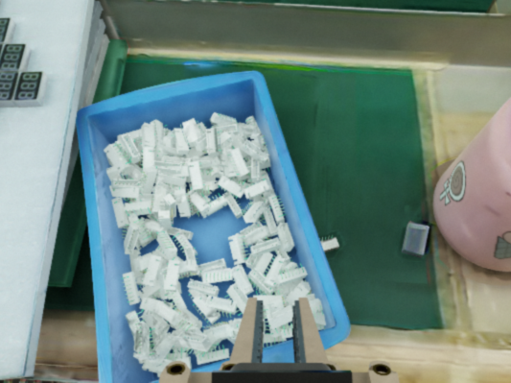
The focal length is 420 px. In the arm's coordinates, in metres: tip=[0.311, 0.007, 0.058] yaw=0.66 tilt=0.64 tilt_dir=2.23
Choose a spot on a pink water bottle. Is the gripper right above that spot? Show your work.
Pink water bottle: at (470, 212)
Where the gripper would land: (277, 331)
Gap right in the image ≈ 0.120 m
Gap up in the image ≈ 0.068 m
Image right, in the arm's axes = (cos(yaw), sin(yaw)) = (cos(0.66), sin(0.66)) = (0.790, 0.613)
Image up, in the arm's axes = (-sin(yaw), cos(yaw)) = (-0.613, 0.790)
Move = gap right * image right + gap up * image up = 0.120 * (0.790, 0.613) + 0.068 * (-0.613, 0.790) = (0.053, 0.127) m
New position = tip + move = (0.311, 0.007) + (0.053, 0.127) = (0.364, 0.134) m
Distance to move = sqrt(0.053^2 + 0.127^2) = 0.138 m
Lined up (within 0.02 m)? 0.138 >= 0.02, so no
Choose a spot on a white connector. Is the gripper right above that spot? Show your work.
White connector: at (214, 133)
Where the gripper would land: (277, 331)
Gap right in the image ≈ -0.045 m
Gap up in the image ≈ 0.133 m
Image right, in the arm's axes = (cos(yaw), sin(yaw)) = (cos(0.66), sin(0.66)) = (0.790, 0.613)
Image up, in the arm's axes = (-sin(yaw), cos(yaw)) = (-0.613, 0.790)
Move = gap right * image right + gap up * image up = -0.045 * (0.790, 0.613) + 0.133 * (-0.613, 0.790) = (-0.117, 0.077) m
New position = tip + move = (0.311, 0.007) + (-0.117, 0.077) = (0.194, 0.084) m
Distance to move = sqrt((-0.117)^2 + 0.077^2) = 0.140 m
Lined up (within 0.02 m)? 0.140 >= 0.02, so no
